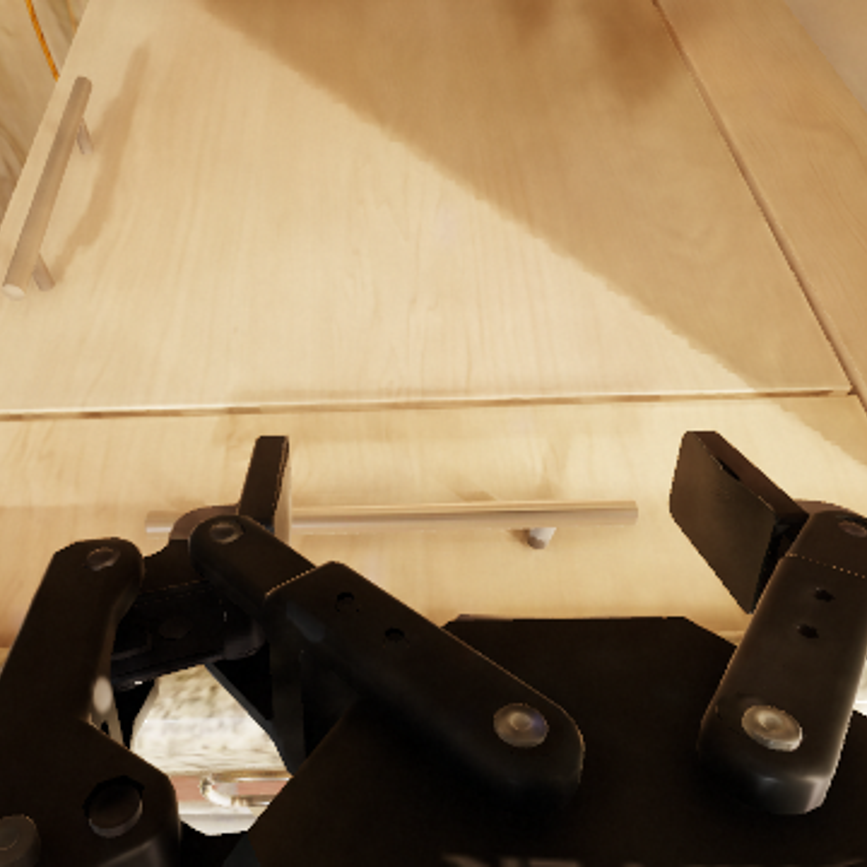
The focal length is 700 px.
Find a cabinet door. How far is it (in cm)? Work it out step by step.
Position in the image: (172, 179)
Edge pixels: (5, 212), (748, 189)
Apparent size = √((748 − 5)² + (212 − 189)²) = 743 px
Real size ≈ 46.3 cm
Distance from the camera = focal length × real size / apparent size = 700 × 46.3 / 743 = 43.6 cm
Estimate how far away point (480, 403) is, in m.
0.354
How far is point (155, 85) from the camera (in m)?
0.520
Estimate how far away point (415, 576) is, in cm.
30.0
